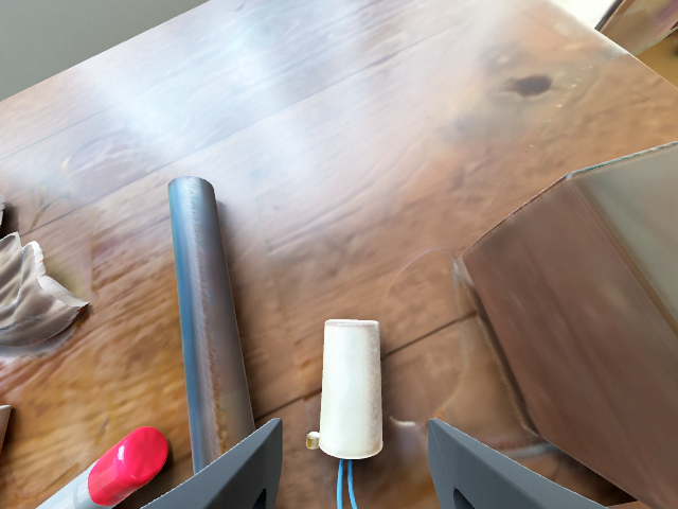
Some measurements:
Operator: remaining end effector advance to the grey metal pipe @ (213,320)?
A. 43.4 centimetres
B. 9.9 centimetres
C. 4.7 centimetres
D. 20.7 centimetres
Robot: C. 4.7 centimetres
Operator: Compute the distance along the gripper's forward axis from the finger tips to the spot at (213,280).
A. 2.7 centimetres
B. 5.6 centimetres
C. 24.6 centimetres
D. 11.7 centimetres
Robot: B. 5.6 centimetres
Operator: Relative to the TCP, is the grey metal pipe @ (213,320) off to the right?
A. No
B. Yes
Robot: A. No
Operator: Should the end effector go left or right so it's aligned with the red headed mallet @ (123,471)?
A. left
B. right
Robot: A. left
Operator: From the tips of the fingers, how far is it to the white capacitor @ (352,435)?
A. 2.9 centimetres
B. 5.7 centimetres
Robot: A. 2.9 centimetres
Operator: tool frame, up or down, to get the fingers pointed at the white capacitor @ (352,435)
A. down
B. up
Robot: A. down
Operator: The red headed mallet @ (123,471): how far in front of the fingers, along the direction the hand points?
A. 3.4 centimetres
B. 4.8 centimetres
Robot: A. 3.4 centimetres
